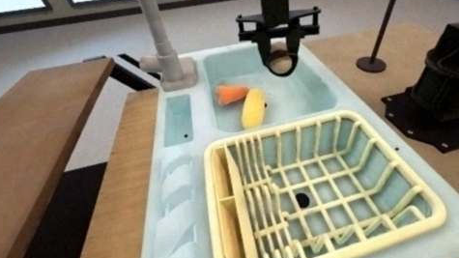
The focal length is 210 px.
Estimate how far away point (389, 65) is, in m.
0.603
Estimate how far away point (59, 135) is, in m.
0.271
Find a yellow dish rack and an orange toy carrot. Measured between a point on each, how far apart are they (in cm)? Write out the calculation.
Yellow dish rack: pixel (216, 177), depth ≈ 20.5 cm
Orange toy carrot: pixel (228, 97), depth ≈ 36.1 cm
Difference across the image ≈ 8.1 cm
Depth difference = 36.1 - 20.5 = 15.6 cm
Distance = sqrt(difference across the image^2 + depth difference^2) = sqrt(8.1^2 + 15.6^2) = 17.6 cm
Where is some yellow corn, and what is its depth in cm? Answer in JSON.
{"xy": [255, 97], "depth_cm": 33.7}
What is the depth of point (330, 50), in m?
0.687
